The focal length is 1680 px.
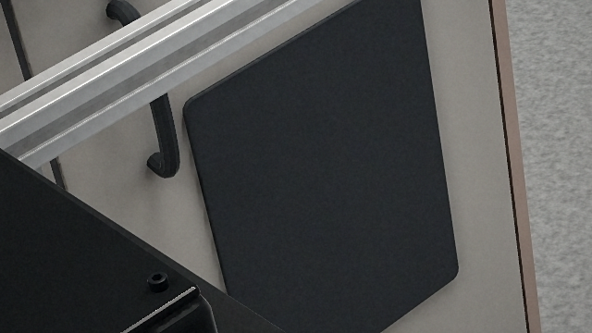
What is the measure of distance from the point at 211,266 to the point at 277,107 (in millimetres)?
85

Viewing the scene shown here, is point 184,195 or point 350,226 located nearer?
point 184,195

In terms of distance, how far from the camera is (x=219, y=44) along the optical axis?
1.917 feet

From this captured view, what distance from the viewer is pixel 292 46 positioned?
79.7cm

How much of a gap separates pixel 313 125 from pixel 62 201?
0.44 m

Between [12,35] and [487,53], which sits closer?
[12,35]

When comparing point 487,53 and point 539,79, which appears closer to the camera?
point 487,53

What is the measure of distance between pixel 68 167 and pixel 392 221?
218 millimetres

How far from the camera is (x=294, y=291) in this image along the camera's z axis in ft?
2.82

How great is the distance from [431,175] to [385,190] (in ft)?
0.11

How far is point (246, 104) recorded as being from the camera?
2.595ft

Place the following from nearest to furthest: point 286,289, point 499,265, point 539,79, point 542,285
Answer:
point 286,289, point 499,265, point 542,285, point 539,79

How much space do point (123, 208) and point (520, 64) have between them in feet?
3.46

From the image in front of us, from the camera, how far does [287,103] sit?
80.8cm

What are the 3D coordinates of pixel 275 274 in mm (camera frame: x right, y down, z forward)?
(-10, 54, 846)

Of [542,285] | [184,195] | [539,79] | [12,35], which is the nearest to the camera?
[12,35]

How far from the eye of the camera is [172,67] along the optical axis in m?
0.58

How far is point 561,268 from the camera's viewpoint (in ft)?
4.86

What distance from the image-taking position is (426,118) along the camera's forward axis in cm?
88.0

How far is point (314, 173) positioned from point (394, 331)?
0.442 feet

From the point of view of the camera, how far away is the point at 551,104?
5.557ft

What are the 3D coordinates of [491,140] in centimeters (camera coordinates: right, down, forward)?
(10.8, -1.5, 92.6)

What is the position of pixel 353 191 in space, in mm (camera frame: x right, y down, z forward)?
(30, 13, 863)
